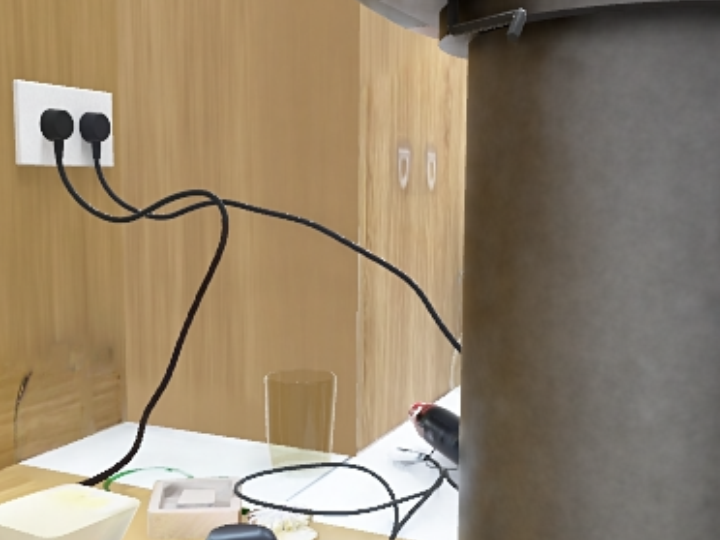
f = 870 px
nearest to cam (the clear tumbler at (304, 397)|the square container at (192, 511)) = The square container
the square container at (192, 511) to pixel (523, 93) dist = 0.495 meters
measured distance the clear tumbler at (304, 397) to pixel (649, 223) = 0.562 meters
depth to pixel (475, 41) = 0.399 meters
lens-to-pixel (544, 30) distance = 0.357 meters
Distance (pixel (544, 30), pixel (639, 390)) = 0.150 meters
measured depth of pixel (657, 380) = 0.349 meters
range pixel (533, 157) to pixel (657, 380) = 0.103 meters
